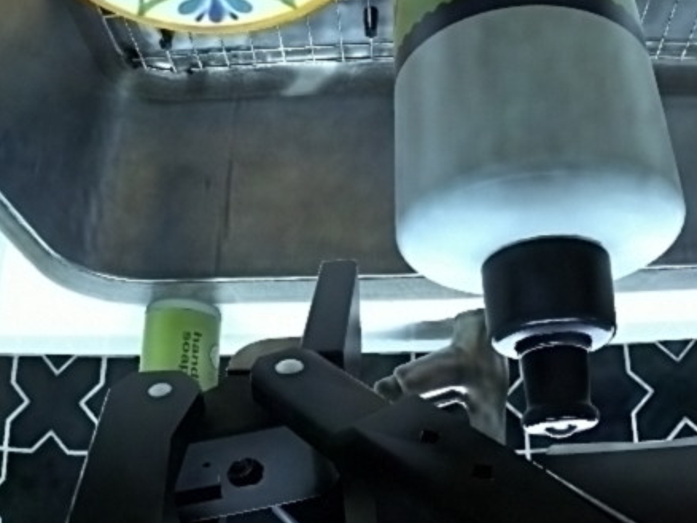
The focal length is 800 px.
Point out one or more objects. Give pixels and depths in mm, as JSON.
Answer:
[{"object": "bottle", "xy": [549, 15], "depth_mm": 151}]

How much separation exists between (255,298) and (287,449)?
0.564m

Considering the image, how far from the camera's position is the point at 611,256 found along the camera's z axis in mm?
160

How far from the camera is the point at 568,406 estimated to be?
142 millimetres

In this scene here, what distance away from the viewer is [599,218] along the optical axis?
147 millimetres

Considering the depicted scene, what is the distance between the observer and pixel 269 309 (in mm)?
682

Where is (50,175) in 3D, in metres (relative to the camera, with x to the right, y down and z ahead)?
(-0.245, -0.069, 0.623)

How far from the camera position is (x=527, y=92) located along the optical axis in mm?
144

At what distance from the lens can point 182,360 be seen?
2.059ft

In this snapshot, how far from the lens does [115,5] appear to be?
0.617m

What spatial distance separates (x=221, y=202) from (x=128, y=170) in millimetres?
96

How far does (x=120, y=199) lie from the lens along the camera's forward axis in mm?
704

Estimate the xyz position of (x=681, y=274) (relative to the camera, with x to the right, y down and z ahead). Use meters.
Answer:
(0.288, 0.012, 0.650)

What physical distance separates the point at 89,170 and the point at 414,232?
0.586 m

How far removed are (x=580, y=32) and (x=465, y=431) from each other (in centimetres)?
9.3
